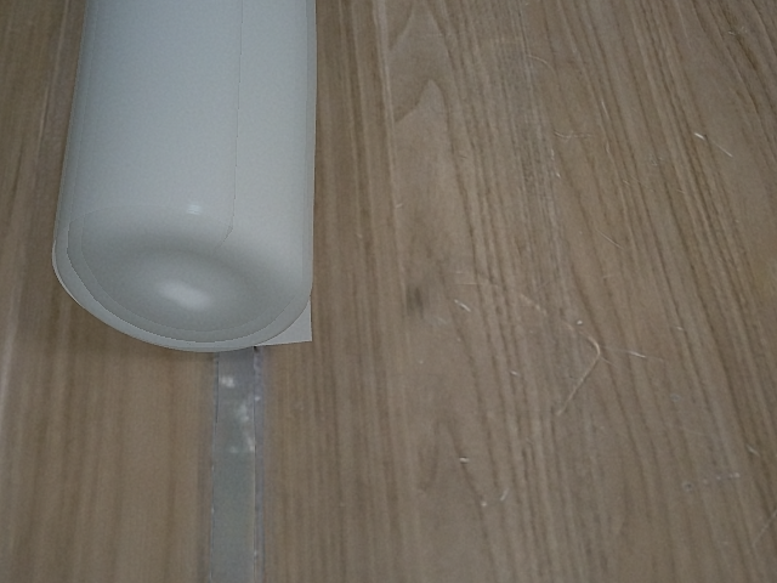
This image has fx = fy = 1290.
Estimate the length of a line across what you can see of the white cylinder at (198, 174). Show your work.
Physical span: about 10.5 cm
Edge pixels: (62, 172), (314, 177)
Span in the image = sqrt((314 - 62)^2 + (177 - 172)^2) = 252 px
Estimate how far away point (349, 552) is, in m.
0.514
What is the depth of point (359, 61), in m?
0.695
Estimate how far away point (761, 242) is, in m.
0.644
